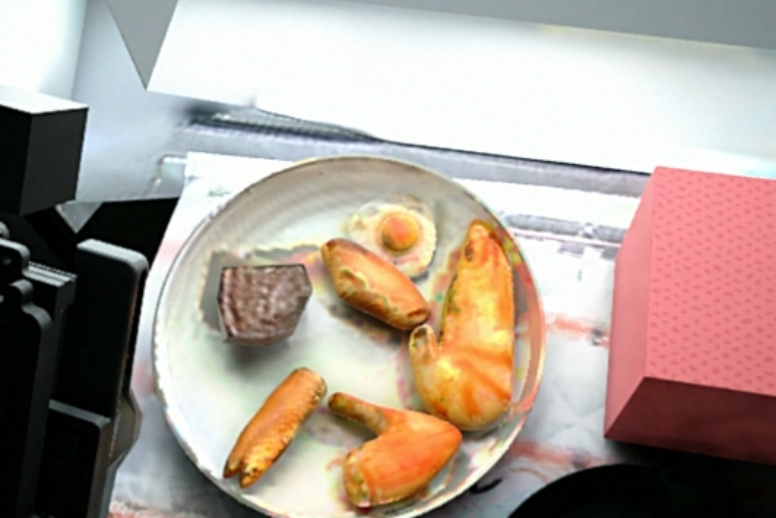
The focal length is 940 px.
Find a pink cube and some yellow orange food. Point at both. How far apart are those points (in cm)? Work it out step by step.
Pink cube: pixel (760, 303), depth ~ 38.0 cm
Yellow orange food: pixel (468, 365), depth ~ 45.0 cm
Gap across the image ~ 11.7 cm
Depth gap = 45.0 - 38.0 = 7.0 cm
Straight-line distance = sqrt(gap across the image**2 + depth gap**2) = sqrt(11.7**2 + 7.0**2) = 13.6 cm
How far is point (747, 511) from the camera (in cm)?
41.7
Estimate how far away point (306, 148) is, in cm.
56.5
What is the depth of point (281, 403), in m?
0.447
